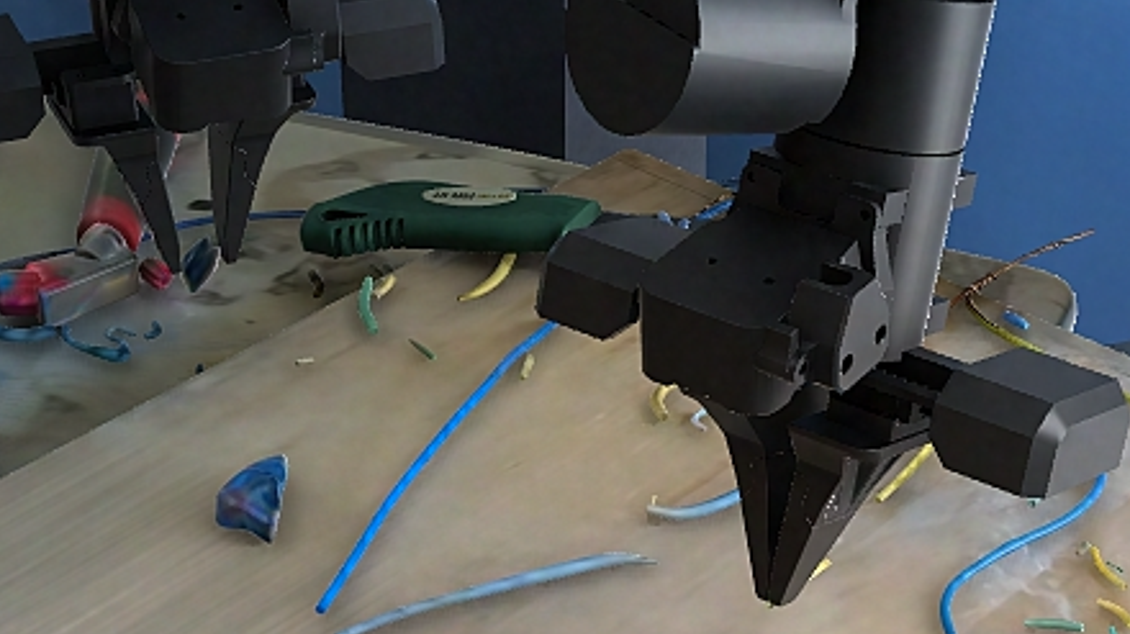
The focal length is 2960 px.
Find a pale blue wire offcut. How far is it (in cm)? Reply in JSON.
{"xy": [602, 558], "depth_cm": 104.0}
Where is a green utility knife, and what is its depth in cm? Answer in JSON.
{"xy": [522, 227], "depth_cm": 119.8}
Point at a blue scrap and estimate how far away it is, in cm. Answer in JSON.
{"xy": [240, 499], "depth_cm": 105.0}
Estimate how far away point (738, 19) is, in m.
0.81
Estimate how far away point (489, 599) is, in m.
1.03
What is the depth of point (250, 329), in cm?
121.7
